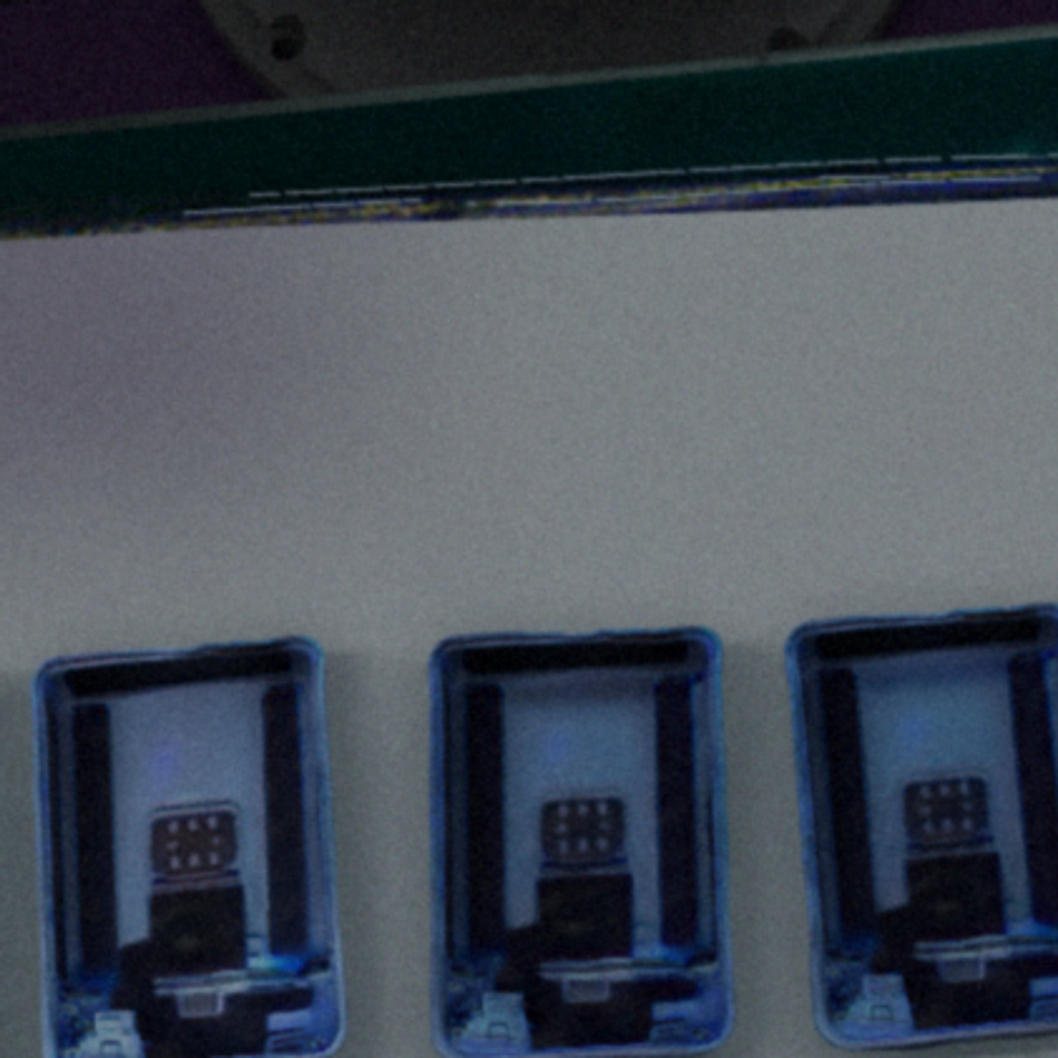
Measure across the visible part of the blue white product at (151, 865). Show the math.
True size ≈ 6.4 cm
Edges: (38, 873), (336, 853)
Size in pixels = √((336 − 38)² + (873 − 853)²) = 299 px
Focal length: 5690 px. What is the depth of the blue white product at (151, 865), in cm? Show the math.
Distance from the camera = focal length × true size ÷ size in pixels = 5690 × 6.4 ÷ 299 = 121.8 cm
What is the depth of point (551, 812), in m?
1.240
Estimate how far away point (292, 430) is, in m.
1.284
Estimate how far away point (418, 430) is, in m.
1.283
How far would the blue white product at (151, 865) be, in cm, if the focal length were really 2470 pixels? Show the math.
Distance from the camera = focal length × true size ÷ size in pixels = 2470 × 6.4 ÷ 299 = 52.9 cm
